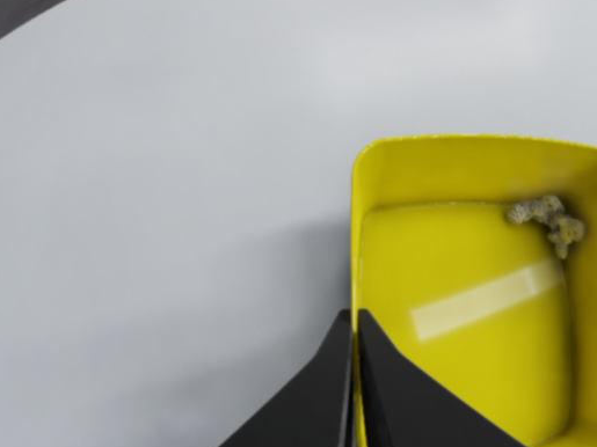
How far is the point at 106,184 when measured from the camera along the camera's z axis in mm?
198

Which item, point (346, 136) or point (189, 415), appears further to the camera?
point (346, 136)

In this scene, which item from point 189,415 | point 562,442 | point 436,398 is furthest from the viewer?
point 189,415

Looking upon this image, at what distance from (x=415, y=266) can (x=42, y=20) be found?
38.8 centimetres

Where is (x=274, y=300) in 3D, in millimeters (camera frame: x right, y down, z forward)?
(-11, 34, 167)

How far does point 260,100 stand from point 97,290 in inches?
5.31

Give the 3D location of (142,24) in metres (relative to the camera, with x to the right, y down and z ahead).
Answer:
(-0.121, -0.146, 0.241)

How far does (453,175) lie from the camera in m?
0.13

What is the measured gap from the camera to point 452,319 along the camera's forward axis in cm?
14.2

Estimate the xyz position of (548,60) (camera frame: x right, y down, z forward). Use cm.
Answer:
(16.1, -10.8, 19.3)

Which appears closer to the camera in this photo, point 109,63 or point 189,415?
point 189,415

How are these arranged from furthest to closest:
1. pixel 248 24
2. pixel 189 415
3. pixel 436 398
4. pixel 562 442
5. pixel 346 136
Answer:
pixel 248 24
pixel 346 136
pixel 189 415
pixel 562 442
pixel 436 398

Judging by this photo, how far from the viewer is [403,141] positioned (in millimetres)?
111

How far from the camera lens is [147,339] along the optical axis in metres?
0.17

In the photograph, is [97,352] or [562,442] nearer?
[562,442]

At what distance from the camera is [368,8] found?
8.64 inches

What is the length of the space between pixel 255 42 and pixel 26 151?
0.18 m

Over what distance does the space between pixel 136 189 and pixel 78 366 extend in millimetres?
100

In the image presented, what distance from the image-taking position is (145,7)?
0.25 m

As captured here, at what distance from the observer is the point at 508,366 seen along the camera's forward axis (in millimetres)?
133

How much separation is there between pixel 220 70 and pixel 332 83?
6.9 cm

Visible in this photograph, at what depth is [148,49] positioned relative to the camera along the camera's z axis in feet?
0.76

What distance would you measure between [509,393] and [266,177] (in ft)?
0.49
